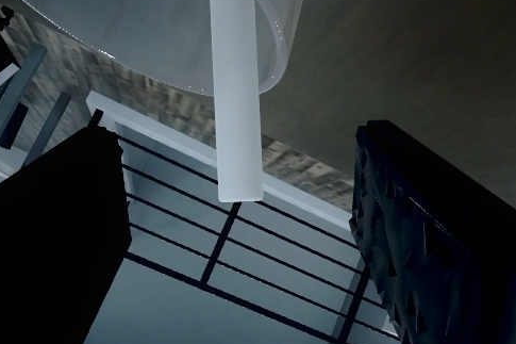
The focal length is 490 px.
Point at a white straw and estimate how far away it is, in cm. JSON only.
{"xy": [236, 94], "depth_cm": 11.8}
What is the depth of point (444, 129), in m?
0.328
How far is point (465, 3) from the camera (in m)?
0.214
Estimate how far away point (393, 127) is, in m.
0.084
